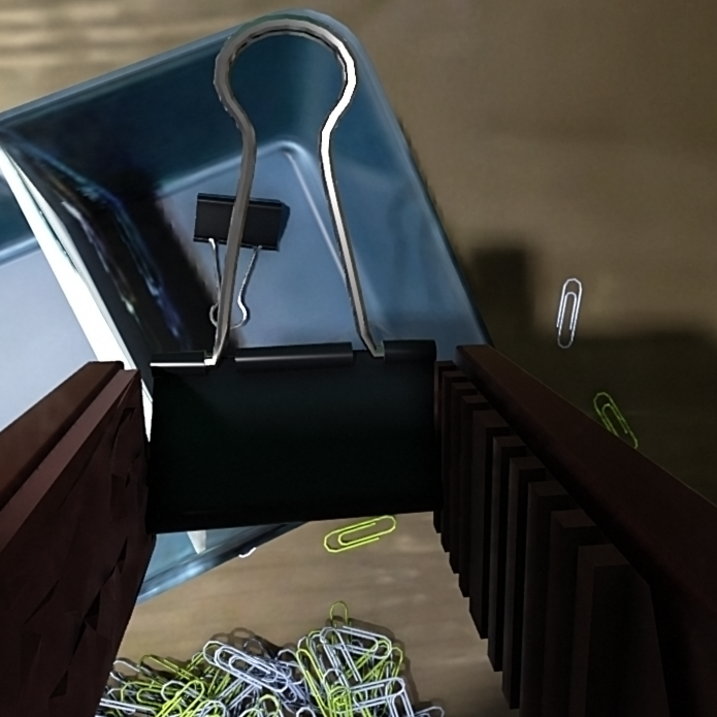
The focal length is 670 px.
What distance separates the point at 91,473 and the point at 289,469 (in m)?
0.03

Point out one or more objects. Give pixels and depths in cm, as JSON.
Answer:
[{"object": "binder clip", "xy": [329, 430], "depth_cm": 7.6}]

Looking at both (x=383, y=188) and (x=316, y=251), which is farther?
(x=316, y=251)

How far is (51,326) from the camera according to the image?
0.854 feet

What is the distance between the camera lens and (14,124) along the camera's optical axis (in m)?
0.17

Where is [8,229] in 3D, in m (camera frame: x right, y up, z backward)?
(-0.125, 0.046, -0.237)

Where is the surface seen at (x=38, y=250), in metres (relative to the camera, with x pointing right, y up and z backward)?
(-0.124, 0.042, -0.258)

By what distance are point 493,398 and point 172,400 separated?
36mm

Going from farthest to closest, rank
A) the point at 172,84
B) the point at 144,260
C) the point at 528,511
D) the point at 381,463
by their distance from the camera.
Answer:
1. the point at 144,260
2. the point at 172,84
3. the point at 381,463
4. the point at 528,511

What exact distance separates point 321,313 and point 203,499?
210 millimetres

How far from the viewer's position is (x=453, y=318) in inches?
8.19

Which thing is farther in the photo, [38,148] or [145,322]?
[145,322]

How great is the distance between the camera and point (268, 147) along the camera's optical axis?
0.27 m

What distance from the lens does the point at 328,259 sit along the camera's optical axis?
0.915 ft

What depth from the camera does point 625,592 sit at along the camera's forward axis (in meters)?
0.04

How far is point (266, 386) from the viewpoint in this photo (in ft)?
0.26

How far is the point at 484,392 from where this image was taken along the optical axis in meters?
0.07

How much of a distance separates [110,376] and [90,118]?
147mm
